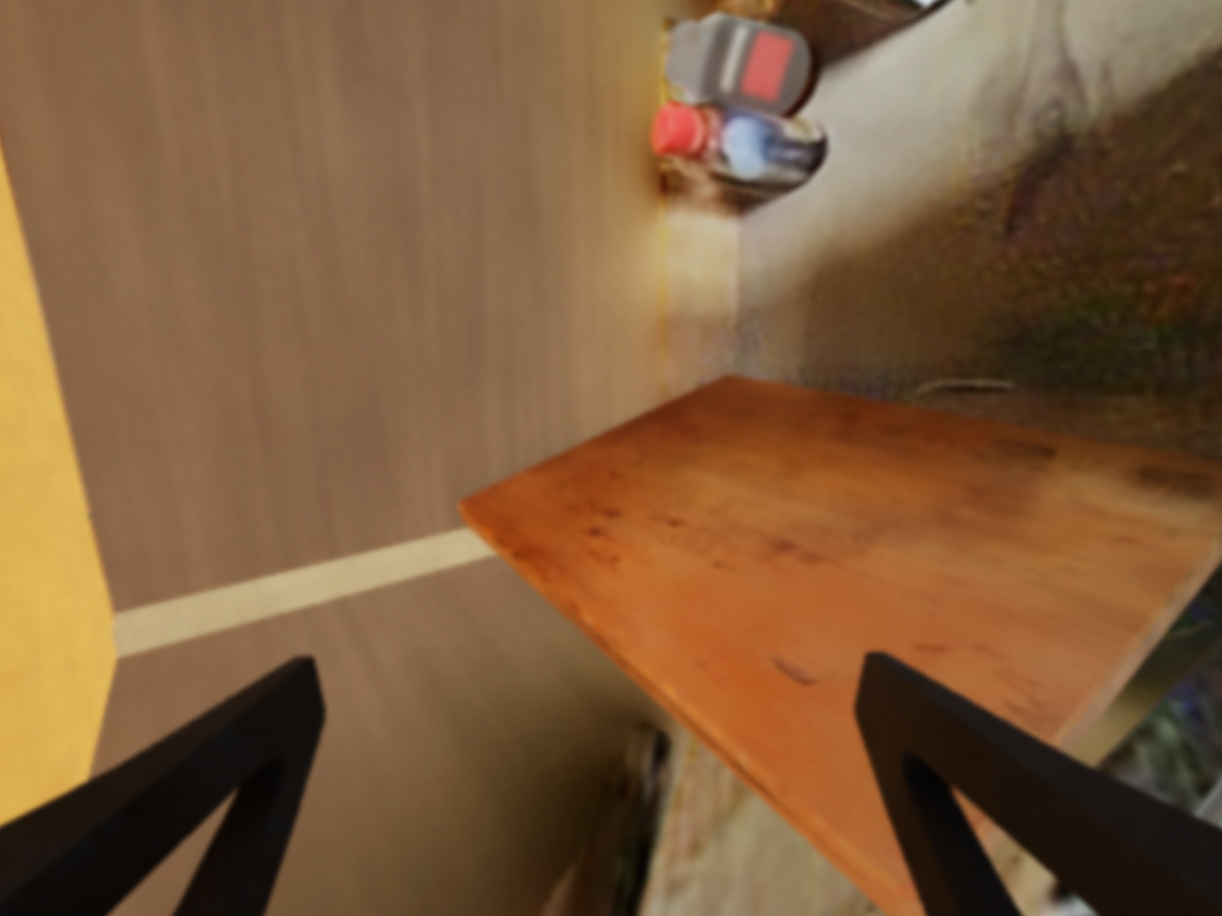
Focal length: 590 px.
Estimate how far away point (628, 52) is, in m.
0.527
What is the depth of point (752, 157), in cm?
51.0
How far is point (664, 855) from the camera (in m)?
0.248
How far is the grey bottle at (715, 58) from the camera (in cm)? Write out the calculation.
Physical size ≈ 12.9 cm
Opposite edges: (666, 49), (807, 75)
Size in the image = √((807 − 666)² + (75 − 49)²) = 143 px
Depth = focal length × physical size ÷ size in the image = 590 × 12.9 ÷ 143 = 53.2 cm
